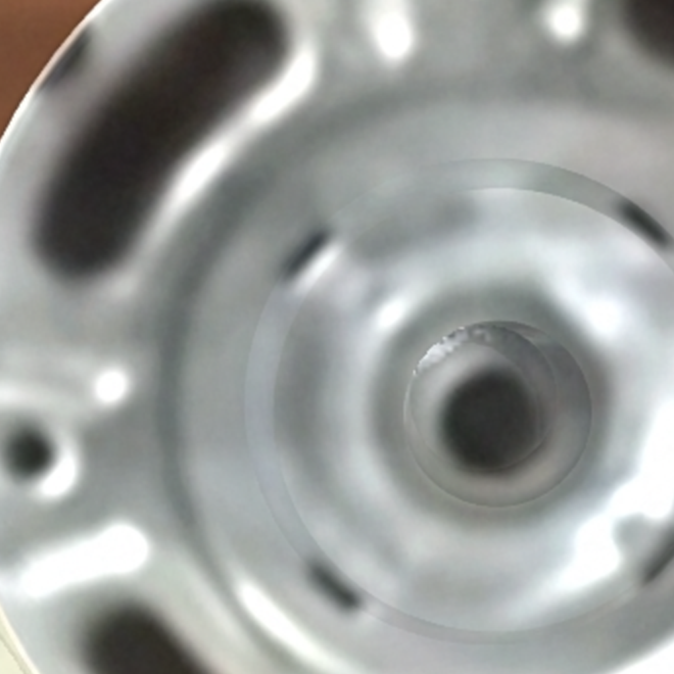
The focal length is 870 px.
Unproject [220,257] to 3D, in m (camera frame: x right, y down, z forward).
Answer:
(-0.010, -0.007, 0.077)

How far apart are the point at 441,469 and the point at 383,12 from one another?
41 mm

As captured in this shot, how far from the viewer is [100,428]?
79mm

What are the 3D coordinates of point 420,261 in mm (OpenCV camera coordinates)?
(7, -6, 72)

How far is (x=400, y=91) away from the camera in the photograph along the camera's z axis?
75 millimetres

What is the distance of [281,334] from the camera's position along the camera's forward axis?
7.4 centimetres

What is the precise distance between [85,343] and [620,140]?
51 mm

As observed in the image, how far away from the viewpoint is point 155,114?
76mm

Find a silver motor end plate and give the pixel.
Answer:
(553,328)

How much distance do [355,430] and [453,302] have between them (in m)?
0.014

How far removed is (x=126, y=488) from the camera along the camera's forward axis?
7.9cm

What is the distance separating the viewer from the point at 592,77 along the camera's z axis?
2.94 inches

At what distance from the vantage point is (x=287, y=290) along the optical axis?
2.97 inches

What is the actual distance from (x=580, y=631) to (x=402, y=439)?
0.083 feet

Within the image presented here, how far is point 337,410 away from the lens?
2.90 inches
